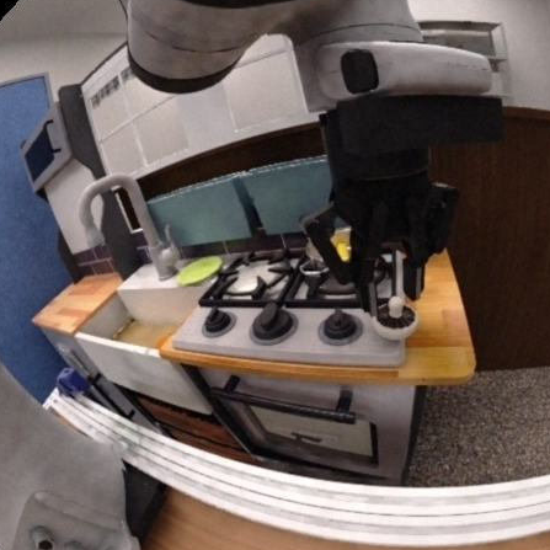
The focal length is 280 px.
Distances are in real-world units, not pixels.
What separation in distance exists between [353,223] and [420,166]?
62 mm

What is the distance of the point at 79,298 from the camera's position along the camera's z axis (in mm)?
671

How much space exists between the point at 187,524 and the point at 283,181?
0.43 meters

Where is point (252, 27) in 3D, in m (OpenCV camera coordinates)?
(-0.016, -0.121, 0.101)

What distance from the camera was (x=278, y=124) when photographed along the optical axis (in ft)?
1.32

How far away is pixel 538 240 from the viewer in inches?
16.84

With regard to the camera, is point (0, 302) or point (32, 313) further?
point (32, 313)

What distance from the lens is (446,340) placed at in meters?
0.24

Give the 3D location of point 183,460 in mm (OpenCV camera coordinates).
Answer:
(-80, 151, 190)

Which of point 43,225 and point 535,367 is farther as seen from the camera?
point 43,225

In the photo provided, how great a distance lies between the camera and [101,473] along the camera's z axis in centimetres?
15.6

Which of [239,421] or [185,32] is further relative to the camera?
[239,421]

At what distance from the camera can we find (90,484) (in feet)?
0.45

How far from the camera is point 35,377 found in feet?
2.22

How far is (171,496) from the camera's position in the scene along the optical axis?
0.585 feet

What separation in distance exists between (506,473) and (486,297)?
46.9 cm

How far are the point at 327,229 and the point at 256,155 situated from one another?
0.47m
